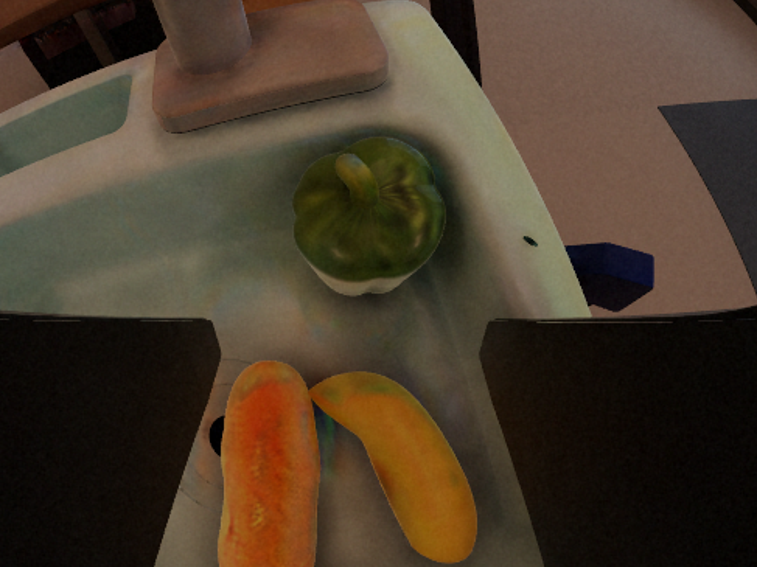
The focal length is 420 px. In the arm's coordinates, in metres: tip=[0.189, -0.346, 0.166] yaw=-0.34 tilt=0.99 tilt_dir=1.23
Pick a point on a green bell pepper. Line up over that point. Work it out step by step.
Green bell pepper: pixel (378, 207)
Spot straight below the gripper: (352, 372)
Gap right in the image ≈ 0.007 m
Gap up in the image ≈ 0.040 m
Image right, in the arm's axes = (cos(yaw), sin(yaw)) = (cos(-0.34), sin(-0.34)) = (0.943, -0.333)
Image up, in the arm's axes = (-sin(yaw), cos(yaw)) = (0.333, 0.943)
Move = gap right * image right + gap up * image up = 0.007 * (0.943, -0.333) + 0.040 * (0.333, 0.943) = (0.020, 0.035) m
Goal = tip + move = (0.189, -0.346) + (0.020, 0.035) = (0.209, -0.311) m
Length of the move = sqrt(0.020^2 + 0.035^2) = 0.040 m
Lined up before moving (within 0.02 m)? 0.040 >= 0.02, so no
